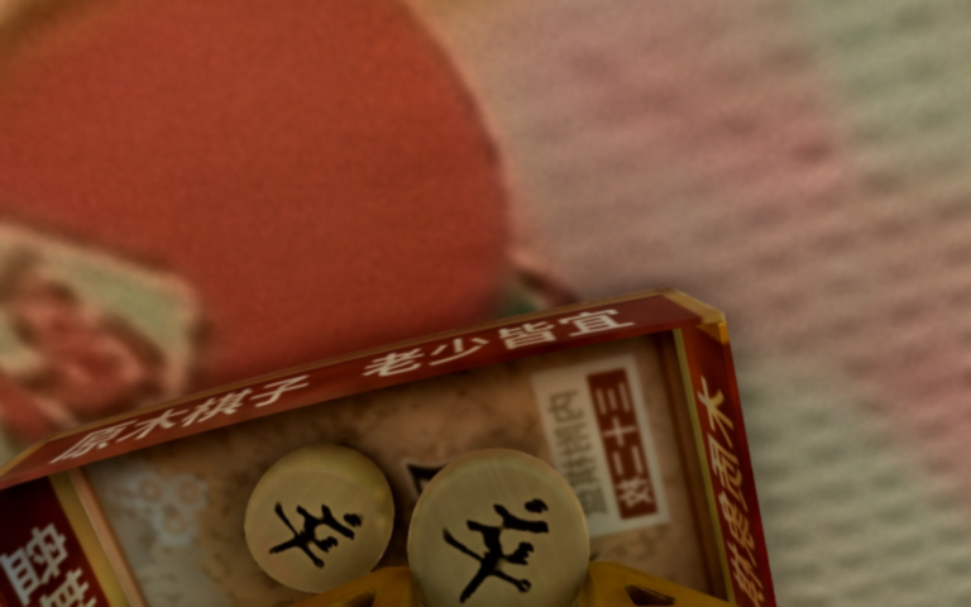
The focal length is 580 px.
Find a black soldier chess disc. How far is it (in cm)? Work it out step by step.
Pixel: (321, 516)
Endpoints: (249, 546), (389, 488)
Apparent span = sqrt((389 - 249)^2 + (546 - 488)^2) = 152 px
Physical span: about 2.7 cm
Depth = focal length * physical span / apparent span = 580 * 2.7 / 152 = 10.3 cm
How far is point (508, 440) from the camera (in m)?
0.11
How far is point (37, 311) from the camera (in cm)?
10.9
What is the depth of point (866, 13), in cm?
9.8
